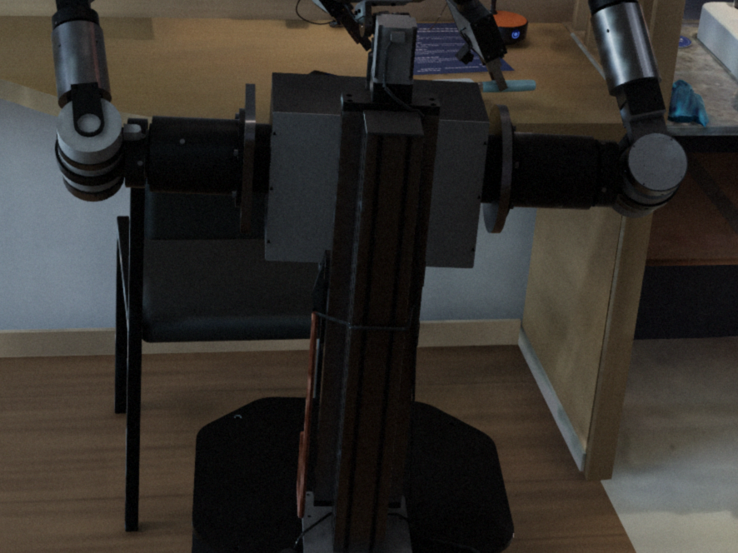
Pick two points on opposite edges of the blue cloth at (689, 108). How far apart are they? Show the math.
True size ≈ 6.5 cm
Opposite edges: (687, 123), (692, 88)
Apparent size = √((692 − 687)² + (123 − 88)²) = 35 px
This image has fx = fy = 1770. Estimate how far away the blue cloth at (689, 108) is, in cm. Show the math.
Distance = focal length × true size / apparent size = 1770 × 6.5 / 35 = 328.7 cm
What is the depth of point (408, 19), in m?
2.511
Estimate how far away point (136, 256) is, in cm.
305.0
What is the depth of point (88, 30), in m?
2.871
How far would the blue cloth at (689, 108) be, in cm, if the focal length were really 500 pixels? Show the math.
Distance = focal length × true size / apparent size = 500 × 6.5 / 35 = 92.9 cm
